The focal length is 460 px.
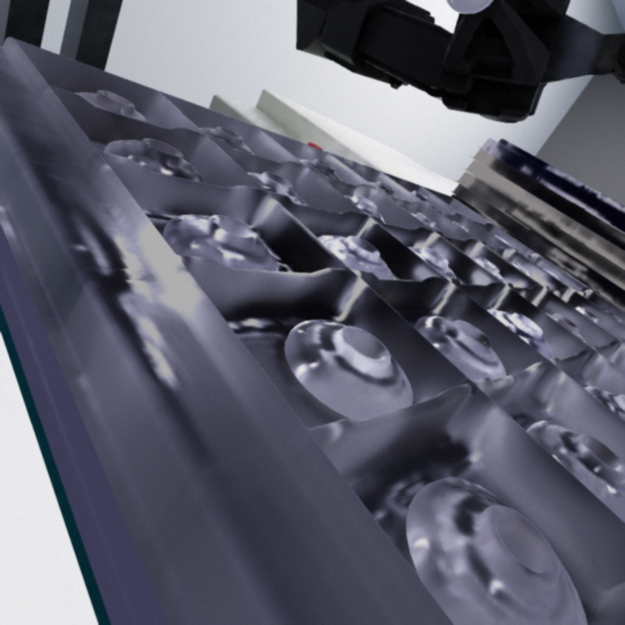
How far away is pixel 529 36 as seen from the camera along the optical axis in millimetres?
289

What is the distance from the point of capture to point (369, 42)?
0.513m

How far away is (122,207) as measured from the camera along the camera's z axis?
12.1 cm

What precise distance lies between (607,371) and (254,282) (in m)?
0.185

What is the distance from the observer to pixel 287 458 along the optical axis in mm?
79

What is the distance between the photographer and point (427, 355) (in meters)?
0.134

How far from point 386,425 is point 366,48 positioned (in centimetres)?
52.9

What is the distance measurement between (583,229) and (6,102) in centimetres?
50.4

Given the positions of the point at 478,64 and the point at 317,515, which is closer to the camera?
the point at 317,515

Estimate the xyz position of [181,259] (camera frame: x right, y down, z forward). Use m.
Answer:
(-0.030, -0.012, 0.107)

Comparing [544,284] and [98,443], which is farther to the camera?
[544,284]

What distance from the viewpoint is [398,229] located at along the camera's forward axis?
256 mm

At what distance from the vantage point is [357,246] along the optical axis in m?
0.190

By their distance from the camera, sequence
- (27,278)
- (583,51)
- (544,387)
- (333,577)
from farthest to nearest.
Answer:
1. (583,51)
2. (544,387)
3. (27,278)
4. (333,577)

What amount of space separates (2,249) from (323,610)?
128 mm

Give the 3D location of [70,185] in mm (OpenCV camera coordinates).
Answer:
(-65, -34, 124)

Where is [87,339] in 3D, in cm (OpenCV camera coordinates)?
(-4.5, 0.5, 9.2)

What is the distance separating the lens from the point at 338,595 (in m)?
0.063

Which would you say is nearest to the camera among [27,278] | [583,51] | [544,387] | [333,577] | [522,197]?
[333,577]

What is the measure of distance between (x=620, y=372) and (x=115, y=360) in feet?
0.734

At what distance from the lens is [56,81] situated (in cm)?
21.0
